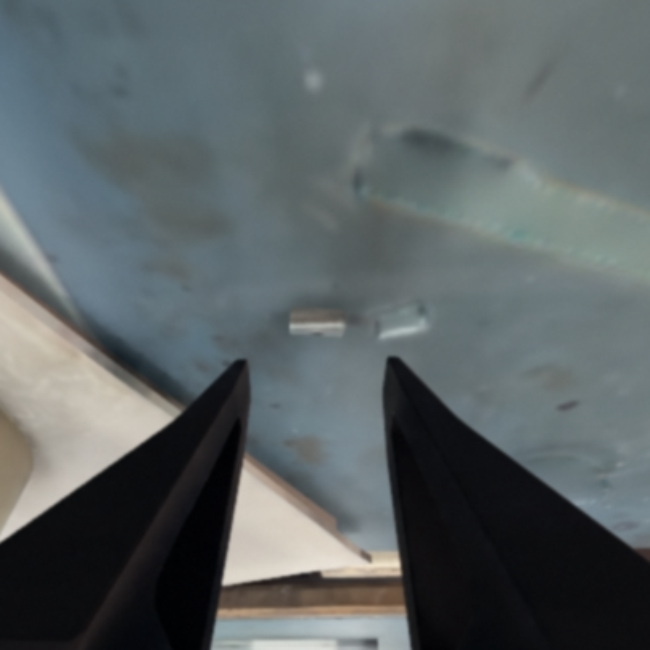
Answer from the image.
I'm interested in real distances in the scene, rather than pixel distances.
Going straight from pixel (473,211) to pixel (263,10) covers 2.6 inches.
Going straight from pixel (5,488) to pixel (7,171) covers 4.2 inches.
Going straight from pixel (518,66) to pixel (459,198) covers 1.2 inches.
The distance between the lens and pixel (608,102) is 3.4 inches.
